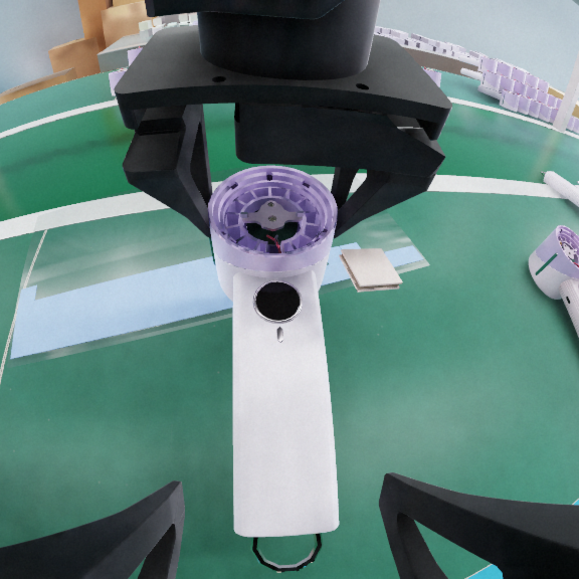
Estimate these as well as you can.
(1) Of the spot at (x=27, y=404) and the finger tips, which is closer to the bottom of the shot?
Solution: the finger tips
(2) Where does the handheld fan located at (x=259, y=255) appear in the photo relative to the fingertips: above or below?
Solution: above
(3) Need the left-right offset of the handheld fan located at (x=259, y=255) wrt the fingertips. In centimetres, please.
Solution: 0.7 left
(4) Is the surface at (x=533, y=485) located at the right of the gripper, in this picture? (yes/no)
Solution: yes
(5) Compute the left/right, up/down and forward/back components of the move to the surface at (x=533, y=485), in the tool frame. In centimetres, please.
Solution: 20.8 right, 8.9 down, 5.8 forward
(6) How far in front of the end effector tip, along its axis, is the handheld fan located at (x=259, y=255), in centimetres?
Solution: 5.8
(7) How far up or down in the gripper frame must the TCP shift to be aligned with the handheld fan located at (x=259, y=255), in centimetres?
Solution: 7.7 up
